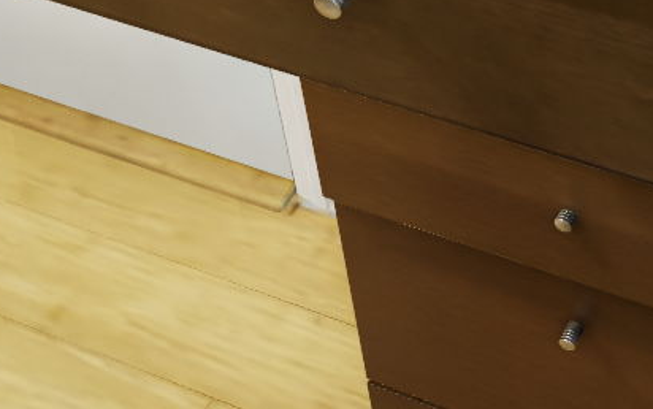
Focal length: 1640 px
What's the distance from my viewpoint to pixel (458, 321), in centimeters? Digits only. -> 114
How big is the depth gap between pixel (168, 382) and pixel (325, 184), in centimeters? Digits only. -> 70
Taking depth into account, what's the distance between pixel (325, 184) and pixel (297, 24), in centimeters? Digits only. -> 44
